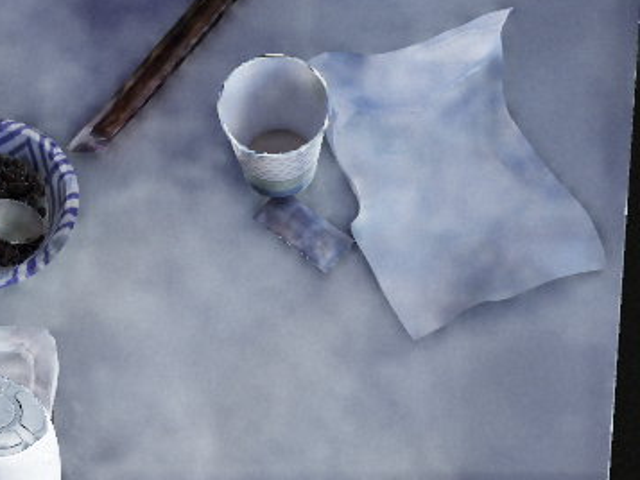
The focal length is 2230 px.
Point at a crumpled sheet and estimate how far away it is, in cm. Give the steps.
Position in the image: (402, 124)
Edges: (405, 48), (500, 300)
Apparent size = √((500 − 405)² + (300 − 48)²) = 269 px
Actual size ≈ 21.2 cm
Distance = focal length × actual size / apparent size = 2230 × 21.2 / 269 = 175.7 cm
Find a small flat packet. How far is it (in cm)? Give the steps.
Position in the image: (294, 221)
Edges: (267, 202), (340, 257)
Apparent size = √((340 − 267)² + (257 − 202)²) = 91 px
Actual size ≈ 7.5 cm
Distance = focal length × actual size / apparent size = 2230 × 7.5 / 91 = 183.8 cm
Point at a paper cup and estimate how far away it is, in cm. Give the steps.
Position in the image: (262, 124)
Edges: (233, 145), (331, 99)
Apparent size = √((331 − 233)² + (145 − 99)²) = 108 px
Actual size ≈ 8.4 cm
Distance = focal length × actual size / apparent size = 2230 × 8.4 / 108 = 173.4 cm
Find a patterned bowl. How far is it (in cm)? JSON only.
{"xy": [11, 142], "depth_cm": 182.0}
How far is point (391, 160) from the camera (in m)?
1.812
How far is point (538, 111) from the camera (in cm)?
182.3
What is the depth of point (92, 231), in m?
1.809
